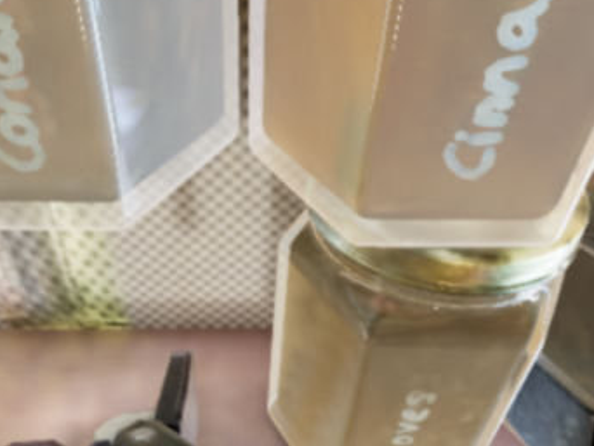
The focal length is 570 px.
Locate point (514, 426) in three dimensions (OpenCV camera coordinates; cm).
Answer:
(5.9, 5.5, 15.6)

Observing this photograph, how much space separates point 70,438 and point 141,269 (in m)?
0.06

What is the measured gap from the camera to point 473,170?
0.327 ft

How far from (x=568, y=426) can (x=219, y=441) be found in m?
0.11

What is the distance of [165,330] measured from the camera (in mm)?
222

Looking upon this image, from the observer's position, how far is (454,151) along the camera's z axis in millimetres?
97

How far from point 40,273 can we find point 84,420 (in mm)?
55

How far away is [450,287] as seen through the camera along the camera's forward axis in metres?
0.12

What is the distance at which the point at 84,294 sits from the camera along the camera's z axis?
8.15 inches

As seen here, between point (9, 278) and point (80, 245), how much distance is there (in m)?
0.03

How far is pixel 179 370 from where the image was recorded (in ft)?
0.45

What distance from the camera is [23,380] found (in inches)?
7.84

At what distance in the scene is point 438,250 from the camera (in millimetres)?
115

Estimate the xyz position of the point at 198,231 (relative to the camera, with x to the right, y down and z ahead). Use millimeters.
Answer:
(-33, 3, 192)

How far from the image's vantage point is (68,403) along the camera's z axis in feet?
0.63

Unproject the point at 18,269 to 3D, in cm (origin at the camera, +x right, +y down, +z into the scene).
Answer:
(-9.9, 1.7, 19.7)

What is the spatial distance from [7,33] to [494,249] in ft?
0.31

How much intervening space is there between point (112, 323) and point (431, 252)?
0.15 metres
